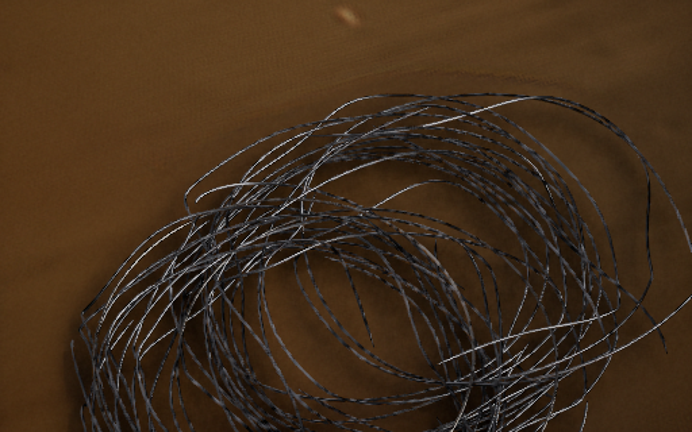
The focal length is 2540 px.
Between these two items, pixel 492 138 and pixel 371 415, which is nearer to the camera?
pixel 371 415

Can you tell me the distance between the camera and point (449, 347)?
545 mm

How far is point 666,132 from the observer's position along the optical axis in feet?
1.923

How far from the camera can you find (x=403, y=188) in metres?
0.576

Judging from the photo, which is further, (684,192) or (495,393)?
(684,192)

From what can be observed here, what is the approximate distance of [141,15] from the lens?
0.607 meters

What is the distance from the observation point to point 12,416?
0.540 m

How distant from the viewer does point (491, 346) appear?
0.551 meters

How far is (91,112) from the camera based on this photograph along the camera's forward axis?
23.18 inches

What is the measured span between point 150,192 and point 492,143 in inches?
3.12

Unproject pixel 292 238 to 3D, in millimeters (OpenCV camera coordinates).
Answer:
(-12, 5, 561)

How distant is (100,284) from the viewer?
56.0 centimetres

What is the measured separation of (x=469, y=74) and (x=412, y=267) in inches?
2.47

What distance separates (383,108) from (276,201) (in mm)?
36

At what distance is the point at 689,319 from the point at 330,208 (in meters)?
0.084

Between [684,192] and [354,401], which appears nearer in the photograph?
[354,401]

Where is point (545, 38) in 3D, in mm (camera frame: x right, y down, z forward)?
(47, -42, 603)

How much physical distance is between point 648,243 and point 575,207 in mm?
19

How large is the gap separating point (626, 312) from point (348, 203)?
6.8 centimetres

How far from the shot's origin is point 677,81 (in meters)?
0.595

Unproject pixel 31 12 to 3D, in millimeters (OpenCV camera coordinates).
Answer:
(-75, -49, 607)
